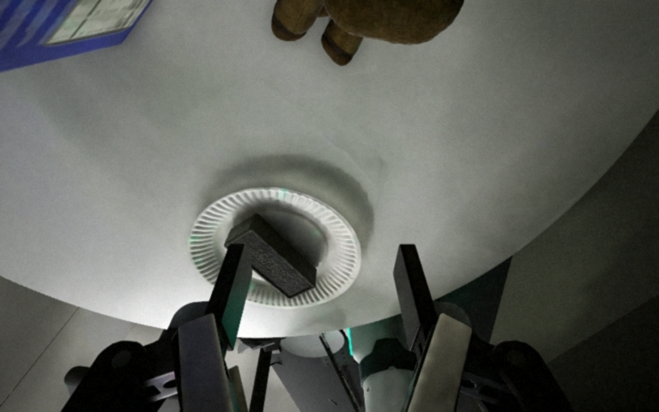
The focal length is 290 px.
### how far the black block at <290, 263> from the spot at <271, 33>
Use inches.
approximately 9.8 inches

### Which is closest to the camera between the spot at <66, 66> and the black block at <290, 263>?
the spot at <66, 66>

### 8 inches: is the spot at <160, 185> farther than that from the camera?
yep

### Is the spot at <255, 279> nearer to the camera than the spot at <45, 115>, or the other way round?
the spot at <45, 115>

### nearer the camera? the spot at <614, 38> or the spot at <367, 229>
the spot at <614, 38>

### Need depth of the spot at <271, 33> from the camera. Use inches.
approximately 9.8 inches

